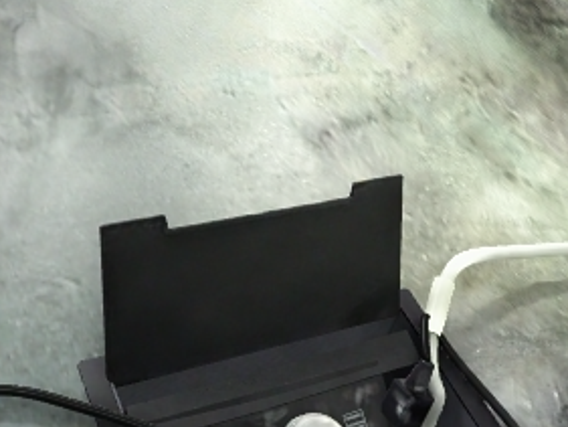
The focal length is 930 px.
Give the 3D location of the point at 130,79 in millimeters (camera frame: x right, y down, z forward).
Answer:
(-121, -105, 723)

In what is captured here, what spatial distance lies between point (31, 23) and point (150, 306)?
328 millimetres

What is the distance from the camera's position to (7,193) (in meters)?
0.607

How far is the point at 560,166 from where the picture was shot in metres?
0.781

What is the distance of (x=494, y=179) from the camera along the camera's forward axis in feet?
2.448

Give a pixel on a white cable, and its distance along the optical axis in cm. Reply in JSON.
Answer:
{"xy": [443, 292], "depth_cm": 60.0}

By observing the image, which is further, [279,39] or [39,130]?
[279,39]

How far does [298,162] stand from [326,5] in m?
0.242

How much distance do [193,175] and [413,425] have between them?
0.748 ft

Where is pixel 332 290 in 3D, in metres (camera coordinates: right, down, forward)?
(0.030, 0.047, 0.587)

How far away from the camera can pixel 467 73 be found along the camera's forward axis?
33.50 inches

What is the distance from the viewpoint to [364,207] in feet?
1.910

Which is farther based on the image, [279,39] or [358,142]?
[279,39]

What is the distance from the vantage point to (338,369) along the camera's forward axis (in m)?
0.578

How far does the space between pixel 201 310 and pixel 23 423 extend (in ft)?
0.372

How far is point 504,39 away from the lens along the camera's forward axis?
0.914m

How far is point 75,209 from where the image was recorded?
24.10 inches
